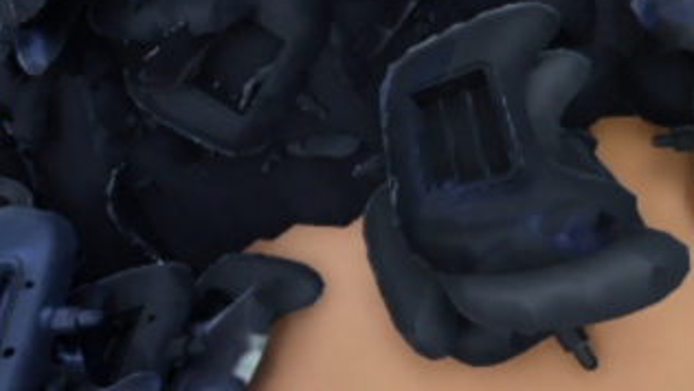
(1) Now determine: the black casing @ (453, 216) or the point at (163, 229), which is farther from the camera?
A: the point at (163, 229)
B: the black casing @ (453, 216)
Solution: A
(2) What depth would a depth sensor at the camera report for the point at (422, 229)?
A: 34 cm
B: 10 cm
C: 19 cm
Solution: C
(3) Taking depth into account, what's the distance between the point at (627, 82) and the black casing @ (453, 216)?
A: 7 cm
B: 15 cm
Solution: B
